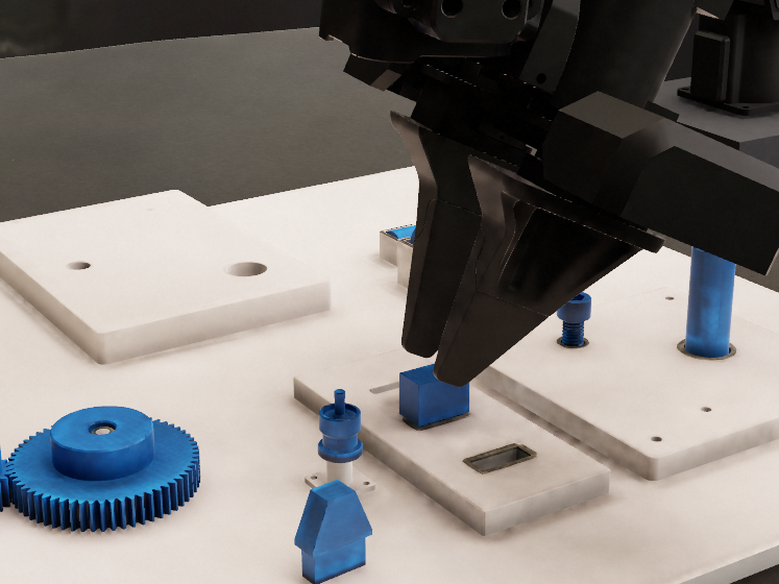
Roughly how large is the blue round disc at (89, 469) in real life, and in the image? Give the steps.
True size ≈ 6.1 cm
Endpoints: (9, 478), (200, 458)
Size in pixels = √((200 - 9)² + (478 - 458)²) = 192 px
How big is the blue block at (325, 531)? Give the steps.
True size ≈ 2.2 cm
Endpoints: (295, 544), (366, 516)
Size in pixels = √((366 - 295)² + (544 - 516)²) = 76 px
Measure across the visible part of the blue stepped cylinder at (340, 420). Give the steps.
True size ≈ 2.3 cm
Endpoints: (340, 389), (340, 462)
Size in pixels = 462 - 389 = 73 px
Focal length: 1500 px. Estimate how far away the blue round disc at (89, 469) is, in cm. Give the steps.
Distance = focal length × true size / size in pixels = 1500 × 6.1 / 192 = 47.7 cm
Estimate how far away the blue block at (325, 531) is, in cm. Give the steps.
Distance = focal length × true size / size in pixels = 1500 × 2.2 / 76 = 43.4 cm
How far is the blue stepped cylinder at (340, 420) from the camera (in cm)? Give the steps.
Distance = focal length × true size / size in pixels = 1500 × 2.3 / 73 = 47.3 cm
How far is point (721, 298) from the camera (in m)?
0.548
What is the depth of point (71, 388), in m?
0.564
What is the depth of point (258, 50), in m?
1.141
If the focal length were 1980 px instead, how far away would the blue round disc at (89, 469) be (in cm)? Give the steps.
Distance = focal length × true size / size in pixels = 1980 × 6.1 / 192 = 62.9 cm
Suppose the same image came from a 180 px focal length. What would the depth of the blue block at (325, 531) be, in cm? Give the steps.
Distance = focal length × true size / size in pixels = 180 × 2.2 / 76 = 5.2 cm
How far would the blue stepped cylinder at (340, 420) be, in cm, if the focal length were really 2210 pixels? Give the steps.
Distance = focal length × true size / size in pixels = 2210 × 2.3 / 73 = 69.6 cm
